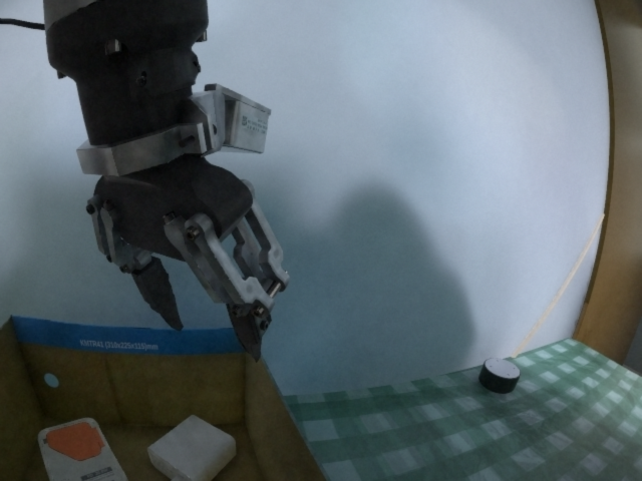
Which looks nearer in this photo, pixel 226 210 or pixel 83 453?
pixel 226 210

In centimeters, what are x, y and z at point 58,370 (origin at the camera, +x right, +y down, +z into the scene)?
(-23.8, 11.8, 18.7)

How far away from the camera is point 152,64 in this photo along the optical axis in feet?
0.268

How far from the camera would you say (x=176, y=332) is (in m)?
0.226

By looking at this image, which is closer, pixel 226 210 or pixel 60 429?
pixel 226 210

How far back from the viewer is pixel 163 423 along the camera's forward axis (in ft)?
0.775

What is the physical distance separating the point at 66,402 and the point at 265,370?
0.215 metres

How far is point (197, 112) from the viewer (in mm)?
100

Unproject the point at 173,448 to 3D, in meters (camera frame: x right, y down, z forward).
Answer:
(-0.120, 0.169, 0.187)

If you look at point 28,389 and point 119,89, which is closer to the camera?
point 119,89

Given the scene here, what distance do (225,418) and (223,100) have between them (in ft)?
0.933

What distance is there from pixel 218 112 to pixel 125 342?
20.5cm

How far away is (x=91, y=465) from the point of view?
14.0 cm

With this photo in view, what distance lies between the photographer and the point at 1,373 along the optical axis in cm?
13.1

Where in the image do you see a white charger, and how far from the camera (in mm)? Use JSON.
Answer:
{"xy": [174, 451], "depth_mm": 184}

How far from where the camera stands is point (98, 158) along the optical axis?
9.0cm

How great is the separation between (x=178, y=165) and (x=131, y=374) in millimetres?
216

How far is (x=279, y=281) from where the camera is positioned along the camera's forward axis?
0.461 ft
